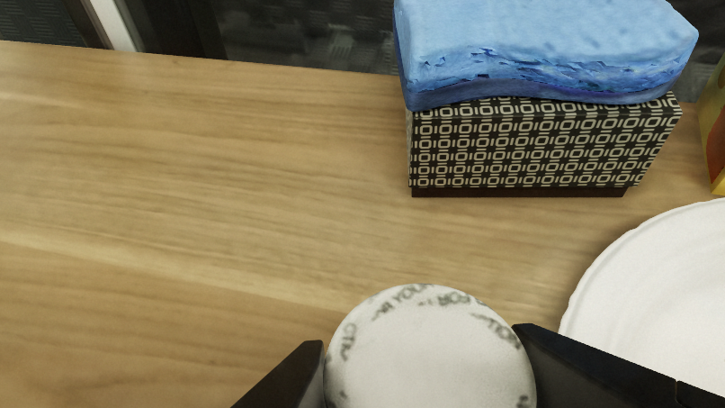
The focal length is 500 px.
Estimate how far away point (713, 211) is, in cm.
22.2
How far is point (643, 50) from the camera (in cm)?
19.2
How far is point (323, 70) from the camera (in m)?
0.340
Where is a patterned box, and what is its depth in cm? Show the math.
Position in the image: (626, 140)
Endpoints: (406, 148), (667, 137)
Apparent size = √((667 - 406)² + (148 - 137)²) = 261 px
Real size ≈ 11.1 cm
Depth = focal length · real size / apparent size = 500 · 11.1 / 261 = 21.3 cm
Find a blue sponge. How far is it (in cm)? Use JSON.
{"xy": [579, 42], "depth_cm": 20.1}
